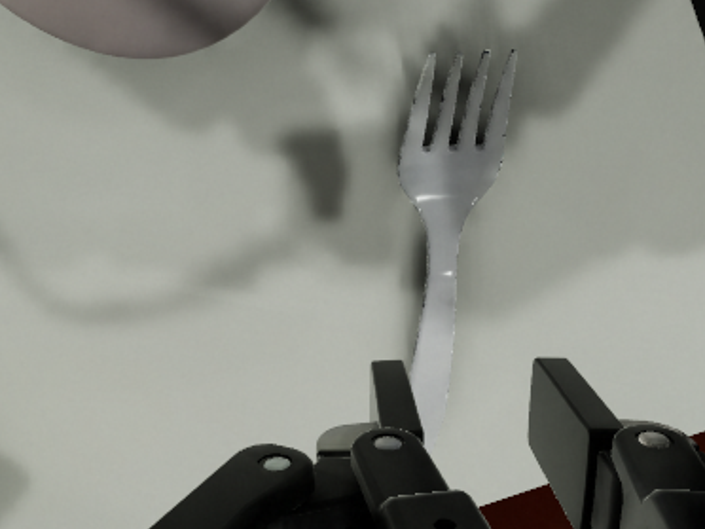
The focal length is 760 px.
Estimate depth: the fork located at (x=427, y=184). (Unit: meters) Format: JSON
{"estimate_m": 0.200}

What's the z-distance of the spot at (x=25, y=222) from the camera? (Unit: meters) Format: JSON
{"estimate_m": 0.203}

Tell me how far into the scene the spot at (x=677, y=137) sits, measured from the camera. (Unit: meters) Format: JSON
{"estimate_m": 0.199}

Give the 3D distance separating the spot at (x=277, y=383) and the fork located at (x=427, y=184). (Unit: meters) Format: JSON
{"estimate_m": 0.090}

